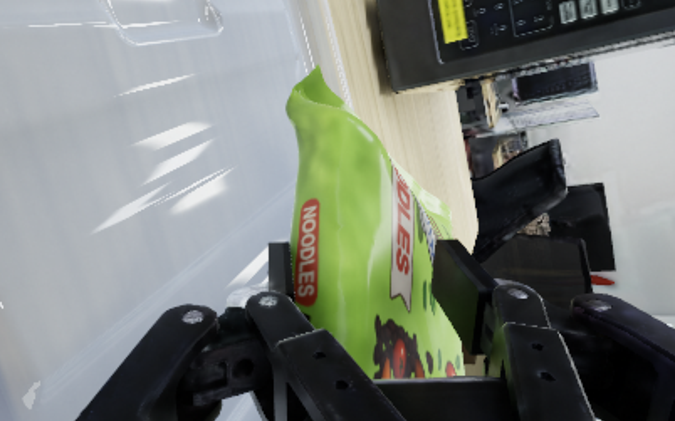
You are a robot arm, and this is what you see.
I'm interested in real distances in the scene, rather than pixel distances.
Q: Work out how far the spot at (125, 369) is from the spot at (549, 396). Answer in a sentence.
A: A string stretched from the spot at (125, 369) to the spot at (549, 396) would measure 8.0 cm.
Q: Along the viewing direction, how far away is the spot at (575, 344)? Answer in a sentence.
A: The spot at (575, 344) has a depth from the camera of 12.5 cm.
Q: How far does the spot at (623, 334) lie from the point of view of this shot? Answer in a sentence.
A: The depth of the spot at (623, 334) is 11.7 cm.
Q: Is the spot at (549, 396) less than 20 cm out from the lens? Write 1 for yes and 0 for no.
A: 1
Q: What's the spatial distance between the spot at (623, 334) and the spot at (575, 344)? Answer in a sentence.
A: The distance separating the spot at (623, 334) and the spot at (575, 344) is roughly 1.2 cm.
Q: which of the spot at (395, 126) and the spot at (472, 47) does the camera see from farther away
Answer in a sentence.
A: Out of the spot at (395, 126) and the spot at (472, 47), the one further from the camera is the spot at (395, 126).
